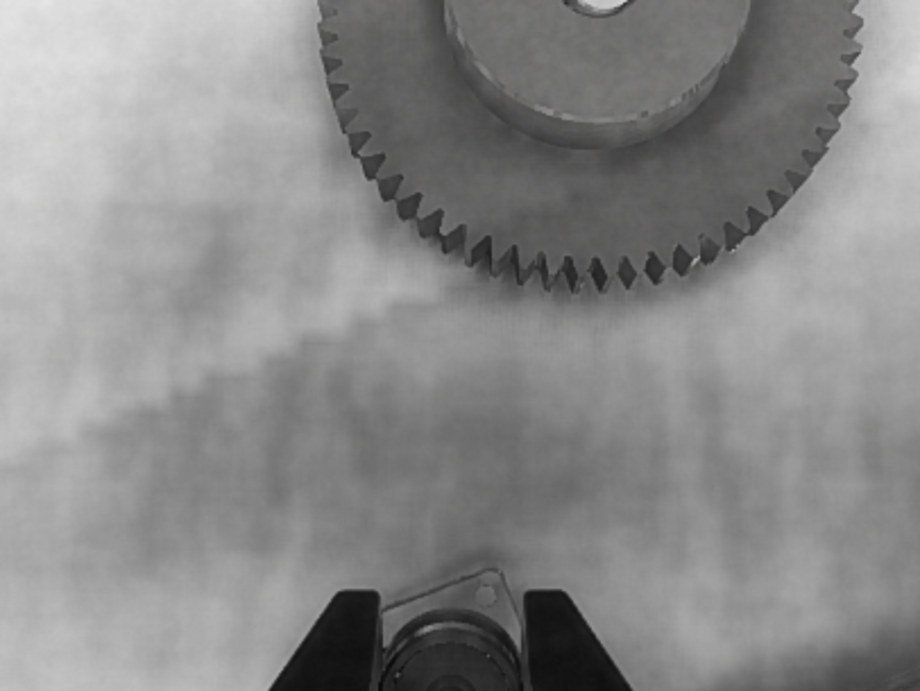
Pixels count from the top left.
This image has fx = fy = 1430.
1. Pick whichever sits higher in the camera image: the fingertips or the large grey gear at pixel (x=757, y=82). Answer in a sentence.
The large grey gear at pixel (x=757, y=82) is higher in the camera image.
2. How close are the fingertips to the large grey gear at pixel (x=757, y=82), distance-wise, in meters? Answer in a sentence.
Measured from the fingertips, the large grey gear at pixel (x=757, y=82) is 0.072 meters away.
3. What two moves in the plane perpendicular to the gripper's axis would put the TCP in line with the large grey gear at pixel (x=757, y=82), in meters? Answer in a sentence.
In gripper coordinates, pointing the fingers straight at the large grey gear at pixel (x=757, y=82) calls for a shift of 0.036 meters to the right and 0.035 meters up.
